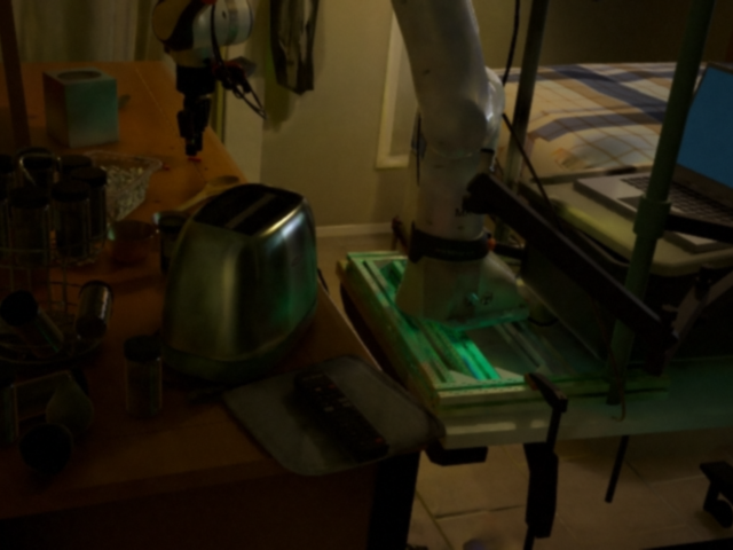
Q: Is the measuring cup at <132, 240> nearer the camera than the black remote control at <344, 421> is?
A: no
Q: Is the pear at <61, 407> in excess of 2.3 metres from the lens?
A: no
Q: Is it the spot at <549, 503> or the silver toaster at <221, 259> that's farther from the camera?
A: spot at <549, 503>
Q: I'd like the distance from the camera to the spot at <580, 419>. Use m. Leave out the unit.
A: 1.44
